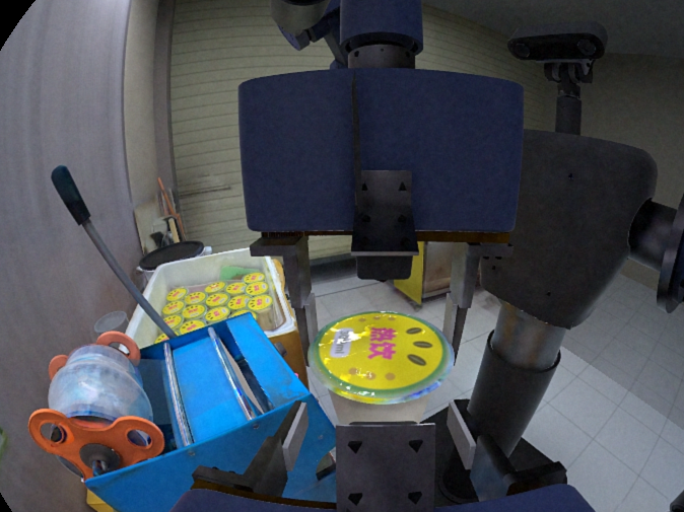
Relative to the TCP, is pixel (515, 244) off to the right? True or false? True
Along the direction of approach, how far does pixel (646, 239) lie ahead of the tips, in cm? 10.0 cm or so.
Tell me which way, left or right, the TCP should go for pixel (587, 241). Going by the photo, right.
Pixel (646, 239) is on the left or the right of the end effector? I'm going with right.
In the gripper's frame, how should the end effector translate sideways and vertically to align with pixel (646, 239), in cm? Move 34.3 cm to the right and 12.3 cm up.
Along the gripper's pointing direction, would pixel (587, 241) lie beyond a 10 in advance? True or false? False
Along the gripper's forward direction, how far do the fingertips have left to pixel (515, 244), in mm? 237 mm or so.
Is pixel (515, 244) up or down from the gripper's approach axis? Move the gripper up.
